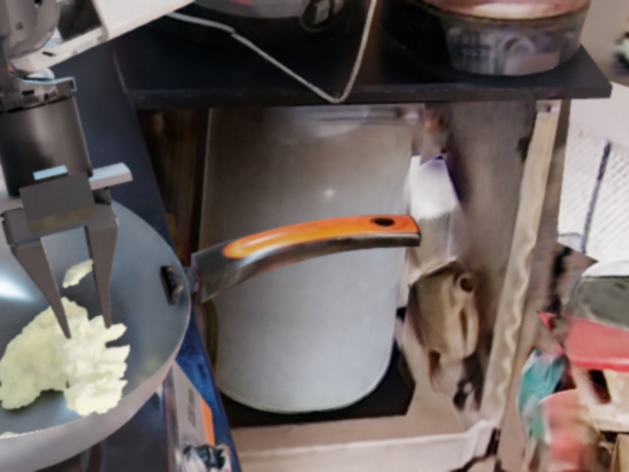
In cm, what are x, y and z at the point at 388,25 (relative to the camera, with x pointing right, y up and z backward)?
(9.7, 27.5, -226.4)

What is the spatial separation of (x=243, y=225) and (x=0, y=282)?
1.073m

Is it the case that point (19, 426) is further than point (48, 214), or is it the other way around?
point (19, 426)

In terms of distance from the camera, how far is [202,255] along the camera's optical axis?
134.7 cm

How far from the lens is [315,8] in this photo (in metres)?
2.187

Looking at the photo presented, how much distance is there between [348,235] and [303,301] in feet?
3.861

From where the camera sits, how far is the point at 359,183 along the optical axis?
2.420m

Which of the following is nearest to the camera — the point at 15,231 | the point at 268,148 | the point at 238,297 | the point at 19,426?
the point at 15,231

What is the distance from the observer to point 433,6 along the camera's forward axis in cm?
217.5

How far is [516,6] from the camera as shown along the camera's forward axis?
2.147m

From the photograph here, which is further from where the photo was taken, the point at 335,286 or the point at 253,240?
the point at 335,286

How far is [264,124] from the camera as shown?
94.12 inches

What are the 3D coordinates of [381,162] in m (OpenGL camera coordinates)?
(0.094, 0.103, -2.420)

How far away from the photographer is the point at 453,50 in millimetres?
2197

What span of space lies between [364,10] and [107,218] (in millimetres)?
1221

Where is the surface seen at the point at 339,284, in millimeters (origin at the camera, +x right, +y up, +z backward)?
(36, -71, -2513)

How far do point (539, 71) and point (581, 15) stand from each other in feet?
0.287

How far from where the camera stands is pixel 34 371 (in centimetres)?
135.4

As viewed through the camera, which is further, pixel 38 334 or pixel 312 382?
pixel 312 382

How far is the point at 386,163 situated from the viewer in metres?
2.427

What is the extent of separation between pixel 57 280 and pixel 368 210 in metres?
1.079

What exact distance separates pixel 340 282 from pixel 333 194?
15.7cm

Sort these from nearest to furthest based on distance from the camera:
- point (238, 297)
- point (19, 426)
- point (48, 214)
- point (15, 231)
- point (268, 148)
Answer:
point (48, 214) < point (15, 231) < point (19, 426) < point (268, 148) < point (238, 297)
